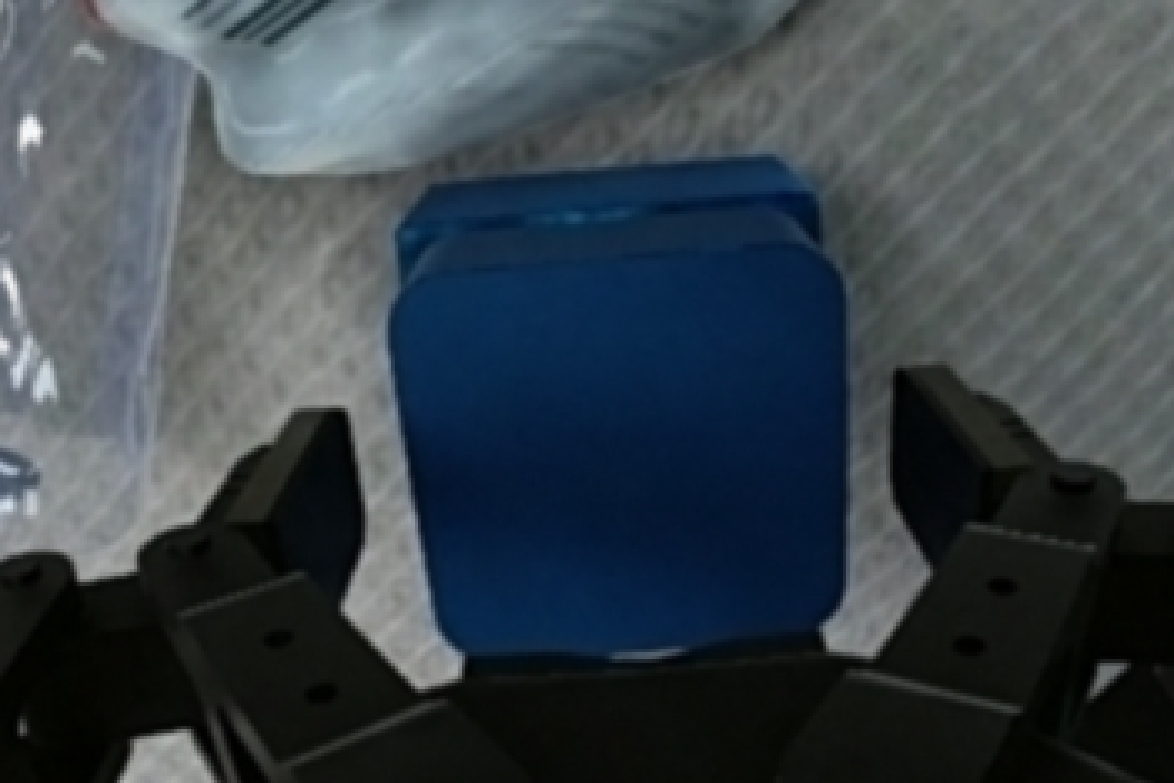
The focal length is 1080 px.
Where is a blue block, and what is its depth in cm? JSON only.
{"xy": [590, 460], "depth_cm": 14.5}
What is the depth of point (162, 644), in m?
0.10
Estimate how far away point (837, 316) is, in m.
0.14
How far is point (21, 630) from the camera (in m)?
0.09
